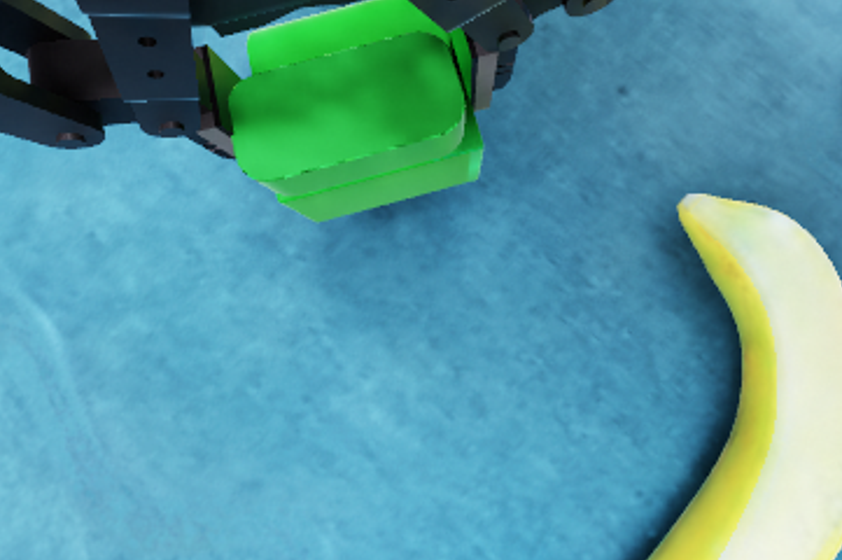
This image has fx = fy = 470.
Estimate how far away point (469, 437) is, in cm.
18.1
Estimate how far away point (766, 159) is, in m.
0.196
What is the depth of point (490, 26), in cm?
9.9
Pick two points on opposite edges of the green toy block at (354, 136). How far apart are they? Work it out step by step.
Actual span: about 6.4 cm
Edges: (321, 12), (374, 207)
Span in the image = sqrt((374 - 321)^2 + (207 - 12)^2) = 202 px
